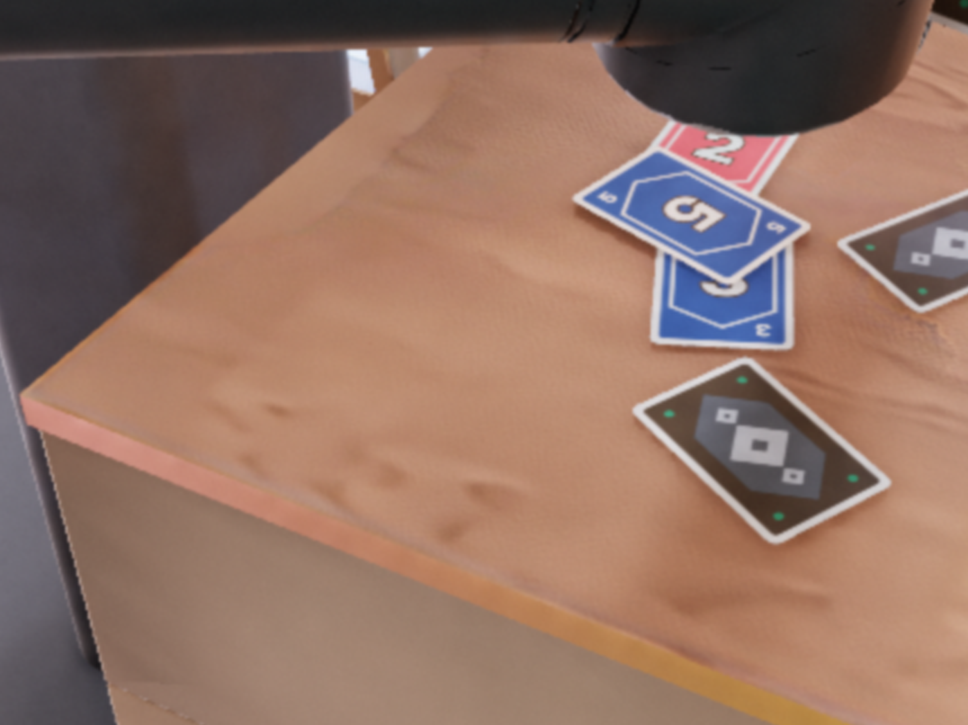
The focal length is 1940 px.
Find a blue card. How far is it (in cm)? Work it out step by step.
Location: (701, 311)
Endpoints: (653, 297), (792, 297)
Apparent span = 792 - 653 = 139 px
Actual span ~ 5.3 cm
Distance from the camera = focal length * actual span / apparent span = 1940 * 5.3 / 139 = 74.0 cm
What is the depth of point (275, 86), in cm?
93.8
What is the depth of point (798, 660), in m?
0.615
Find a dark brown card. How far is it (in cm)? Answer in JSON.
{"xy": [746, 444], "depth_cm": 68.4}
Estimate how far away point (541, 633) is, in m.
0.642
